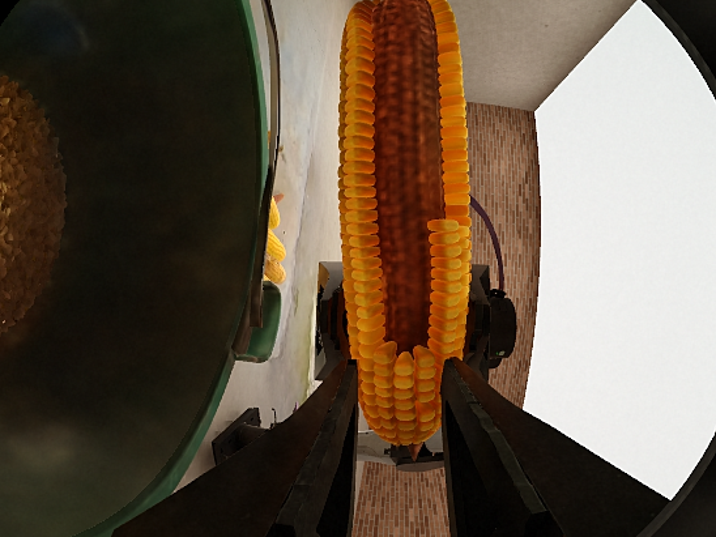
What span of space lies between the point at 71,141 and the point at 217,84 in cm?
17.8

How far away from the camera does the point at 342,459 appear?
0.248 feet

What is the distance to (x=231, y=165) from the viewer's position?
222mm

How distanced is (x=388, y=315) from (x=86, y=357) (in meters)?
0.220

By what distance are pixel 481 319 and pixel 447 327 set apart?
12 mm

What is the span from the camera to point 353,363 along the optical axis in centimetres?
9.3

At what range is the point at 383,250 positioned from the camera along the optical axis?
0.104 metres

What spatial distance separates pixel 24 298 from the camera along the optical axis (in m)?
0.173

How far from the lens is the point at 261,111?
8.41 inches

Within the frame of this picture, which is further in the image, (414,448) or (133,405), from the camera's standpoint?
(133,405)

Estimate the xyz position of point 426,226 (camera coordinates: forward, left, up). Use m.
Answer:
(0.100, -0.022, 0.014)

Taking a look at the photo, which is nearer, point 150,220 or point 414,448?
point 414,448

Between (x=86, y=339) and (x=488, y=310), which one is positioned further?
(x=86, y=339)

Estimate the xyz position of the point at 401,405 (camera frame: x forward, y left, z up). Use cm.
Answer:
(9.8, -1.4, -4.6)

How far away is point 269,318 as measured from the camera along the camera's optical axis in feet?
0.723

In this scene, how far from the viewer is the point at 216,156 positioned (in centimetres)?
21.9

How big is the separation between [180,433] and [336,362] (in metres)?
0.102
